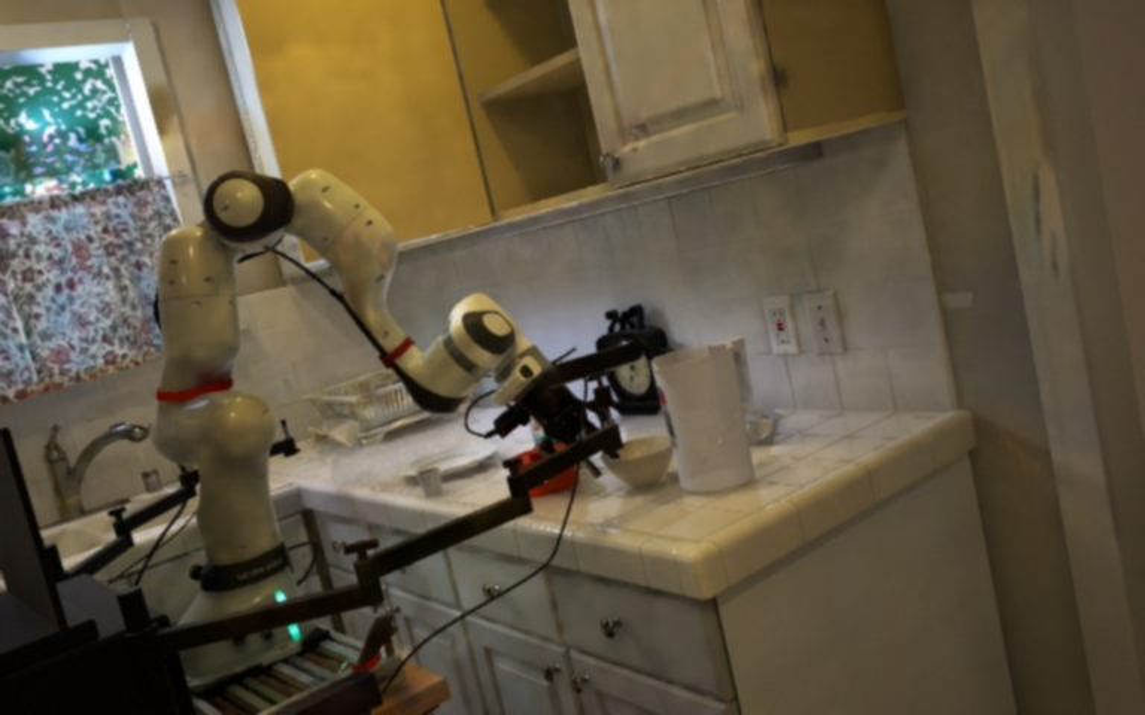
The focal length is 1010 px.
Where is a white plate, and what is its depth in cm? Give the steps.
Pixel: (464, 459)
Edge pixels: (399, 474), (496, 450)
Span in the image = √((496 - 399)² + (474 - 450)²) = 100 px
Actual span ≈ 20.3 cm
Depth = focal length · actual span / span in the image = 1010 · 20.3 / 100 = 205.0 cm
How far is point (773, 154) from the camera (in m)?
1.674
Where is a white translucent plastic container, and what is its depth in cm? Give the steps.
Pixel: (713, 465)
Edge pixels: (696, 347), (728, 488)
Span in the image = √((728 - 696)² + (488 - 347)²) = 145 px
Actual span ≈ 23.3 cm
Depth = focal length · actual span / span in the image = 1010 · 23.3 / 145 = 162.3 cm
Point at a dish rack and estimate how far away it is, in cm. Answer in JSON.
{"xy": [385, 402], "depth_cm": 269.5}
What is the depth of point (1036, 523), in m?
1.584
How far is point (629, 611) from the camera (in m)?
1.416
